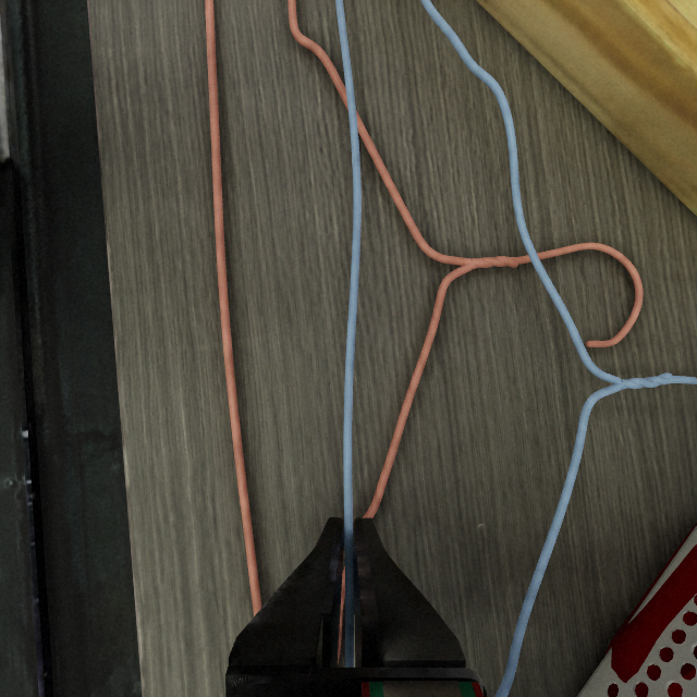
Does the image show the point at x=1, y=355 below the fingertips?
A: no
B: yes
A: no
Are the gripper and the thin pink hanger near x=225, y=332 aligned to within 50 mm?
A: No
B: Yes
A: No
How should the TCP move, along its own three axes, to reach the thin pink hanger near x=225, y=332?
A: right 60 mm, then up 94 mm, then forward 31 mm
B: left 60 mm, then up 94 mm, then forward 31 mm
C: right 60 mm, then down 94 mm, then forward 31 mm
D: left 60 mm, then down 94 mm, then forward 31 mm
B: left 60 mm, then up 94 mm, then forward 31 mm
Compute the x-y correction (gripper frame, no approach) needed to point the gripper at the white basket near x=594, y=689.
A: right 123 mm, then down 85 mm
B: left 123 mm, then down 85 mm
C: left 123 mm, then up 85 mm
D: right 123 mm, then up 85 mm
A: right 123 mm, then down 85 mm
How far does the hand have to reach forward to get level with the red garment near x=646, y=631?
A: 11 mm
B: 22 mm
B: 22 mm
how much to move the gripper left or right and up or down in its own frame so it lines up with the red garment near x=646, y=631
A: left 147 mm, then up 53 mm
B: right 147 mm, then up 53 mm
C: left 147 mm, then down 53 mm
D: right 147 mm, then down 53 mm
D: right 147 mm, then down 53 mm
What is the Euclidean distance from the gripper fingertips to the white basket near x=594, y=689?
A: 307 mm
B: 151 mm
B: 151 mm
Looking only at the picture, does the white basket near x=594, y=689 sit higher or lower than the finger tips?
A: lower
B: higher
A: lower
